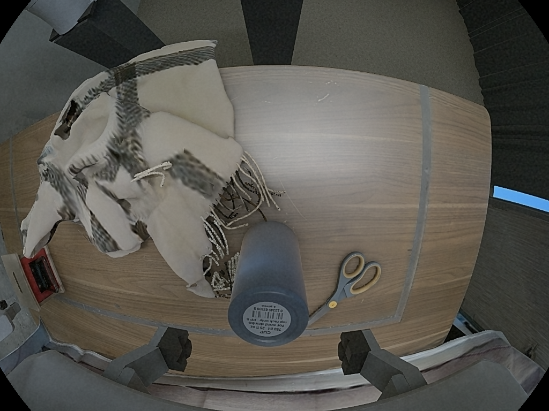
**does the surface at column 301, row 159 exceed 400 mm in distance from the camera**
No.

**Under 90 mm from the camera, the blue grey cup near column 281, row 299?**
No.

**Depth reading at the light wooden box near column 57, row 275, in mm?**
349 mm.

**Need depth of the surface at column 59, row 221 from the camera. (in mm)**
220 mm.

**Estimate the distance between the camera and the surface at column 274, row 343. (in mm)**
173 mm.

